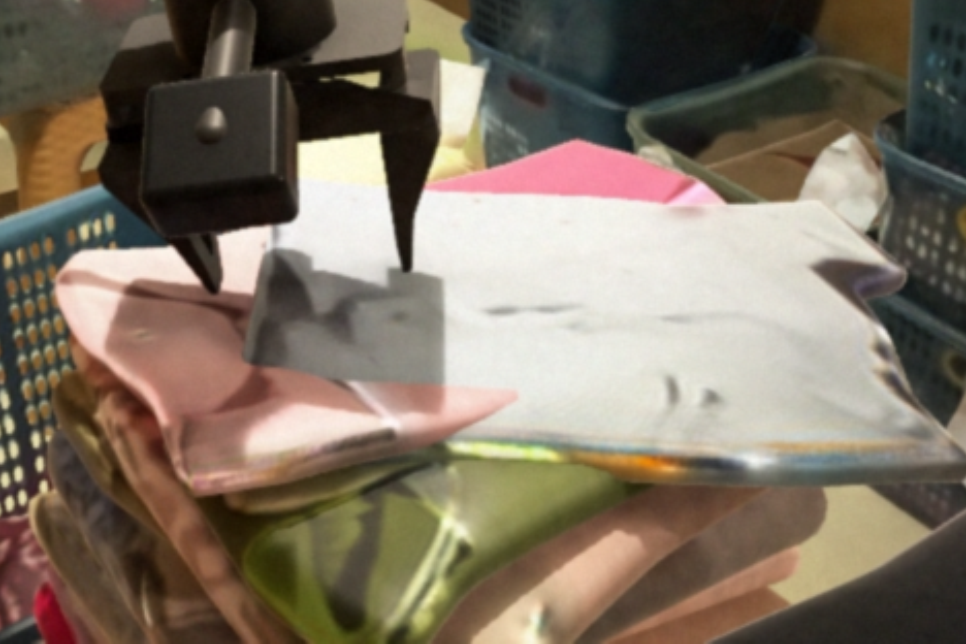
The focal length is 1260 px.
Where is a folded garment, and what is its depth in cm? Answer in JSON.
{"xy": [750, 345], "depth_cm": 47.5}
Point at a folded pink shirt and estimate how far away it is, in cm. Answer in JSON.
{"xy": [226, 420], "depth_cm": 41.0}
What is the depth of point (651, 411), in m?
0.447
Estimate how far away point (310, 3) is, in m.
0.413
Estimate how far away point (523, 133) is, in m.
2.127
